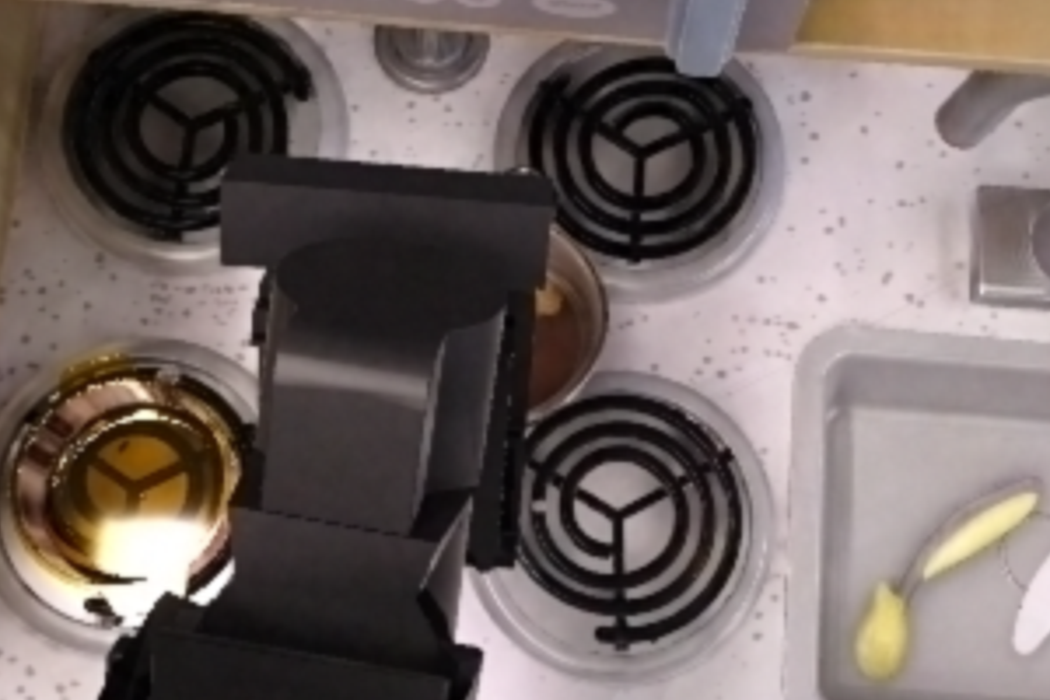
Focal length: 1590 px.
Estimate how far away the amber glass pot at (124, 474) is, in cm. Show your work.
Actual size ≈ 8.6 cm
Edge pixels: (67, 584), (184, 389)
Size in pixels = √((184 - 67)² + (584 - 389)²) = 227 px
Depth = focal length · actual size / size in pixels = 1590 · 8.6 / 227 = 60.2 cm
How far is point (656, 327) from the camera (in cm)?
71.3
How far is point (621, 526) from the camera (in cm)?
67.4
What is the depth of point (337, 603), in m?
0.378
